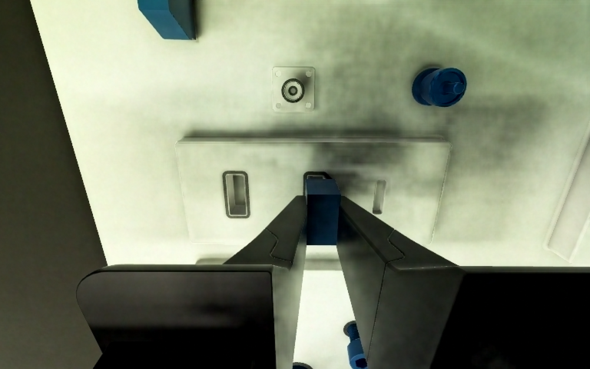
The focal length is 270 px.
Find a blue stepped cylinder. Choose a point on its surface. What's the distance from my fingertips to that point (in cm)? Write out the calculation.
Where the fingertips would meet: at (317, 207), depth ≈ 11.2 cm
Blue stepped cylinder: at (440, 82), depth ≈ 9.9 cm
Forward = object depth - fingertip depth = 9.9 - 11.2 = -1.3 cm
Right of the fingertips ≈ 4.5 cm
Down from the fingertips ≈ -4.7 cm
Straight-line distance = √(forward² + right² + down²) = √((-1.3)² + 4.5² + (-4.7)²) = 6.6 cm
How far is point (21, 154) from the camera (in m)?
0.13
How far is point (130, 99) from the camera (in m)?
0.12
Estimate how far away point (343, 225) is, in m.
0.09
